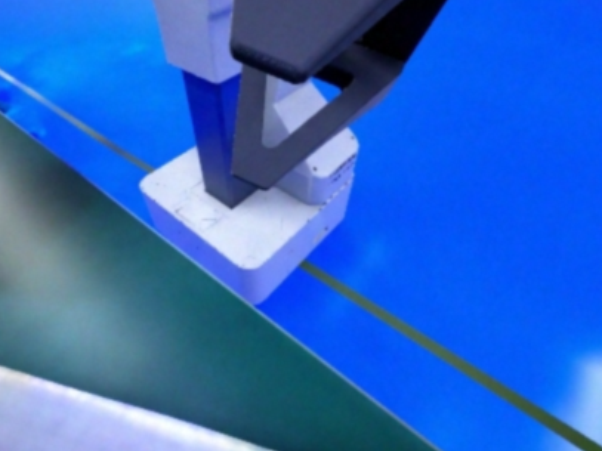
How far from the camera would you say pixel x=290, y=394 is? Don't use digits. one hundred sixty-two millimetres
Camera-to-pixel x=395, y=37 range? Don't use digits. one hundred thirty millimetres
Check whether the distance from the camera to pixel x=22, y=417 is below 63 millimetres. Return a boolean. false
